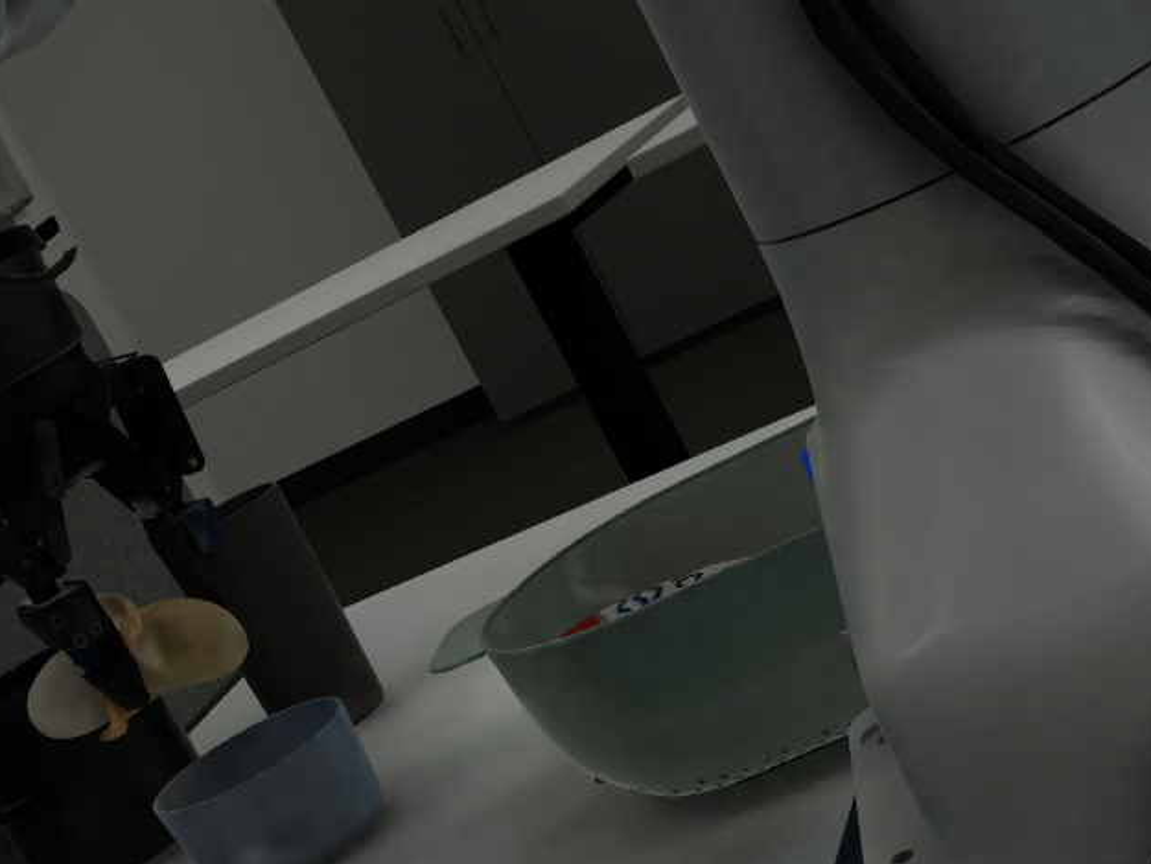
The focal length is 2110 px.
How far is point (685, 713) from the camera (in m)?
0.82
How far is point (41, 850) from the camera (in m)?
1.22
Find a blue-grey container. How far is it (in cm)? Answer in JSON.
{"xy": [299, 789], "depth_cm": 104.4}
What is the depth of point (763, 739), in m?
0.82
